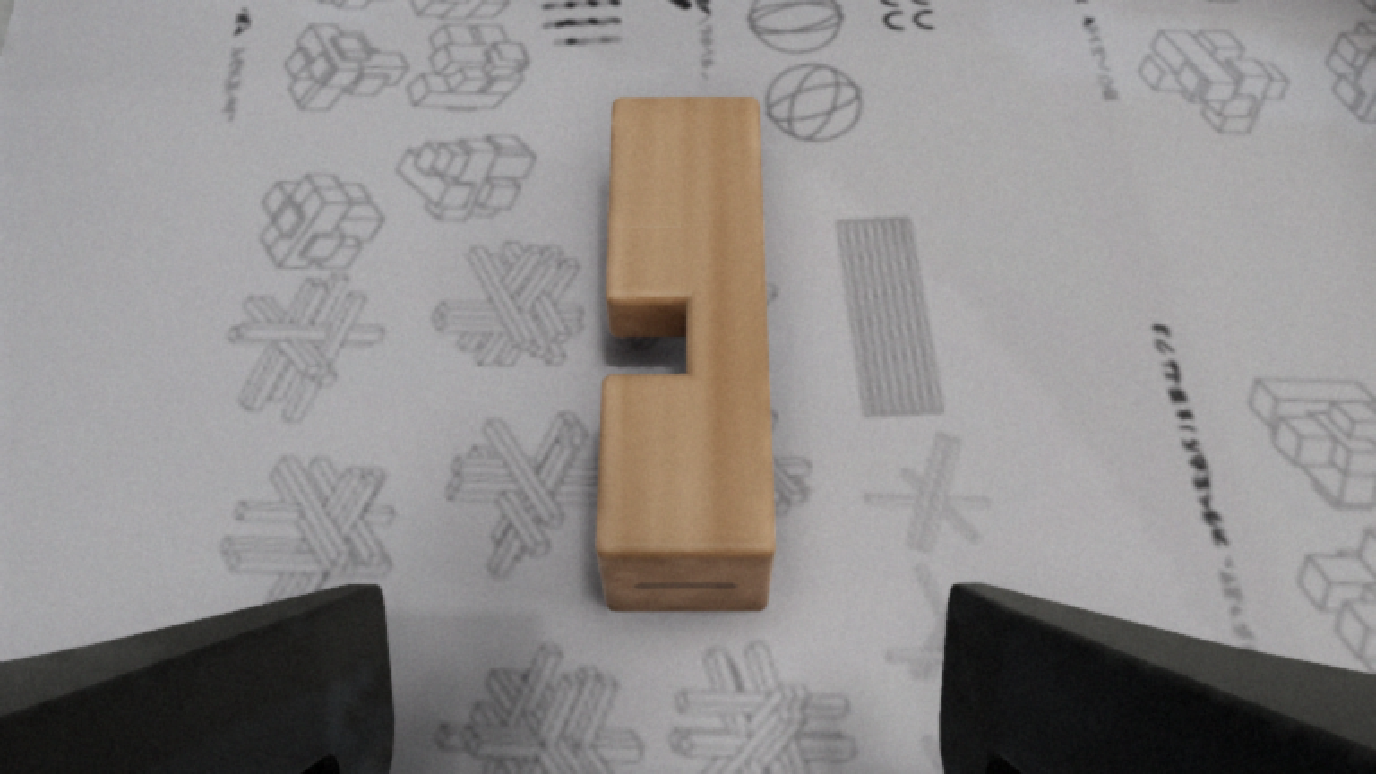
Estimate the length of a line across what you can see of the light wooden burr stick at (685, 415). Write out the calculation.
Real span ≈ 6.4 cm
Edges: (685, 96), (685, 610)
Span in the image = 610 - 96 = 514 px
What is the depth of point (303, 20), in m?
0.19
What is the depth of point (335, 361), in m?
0.16
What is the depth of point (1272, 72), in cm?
18.5
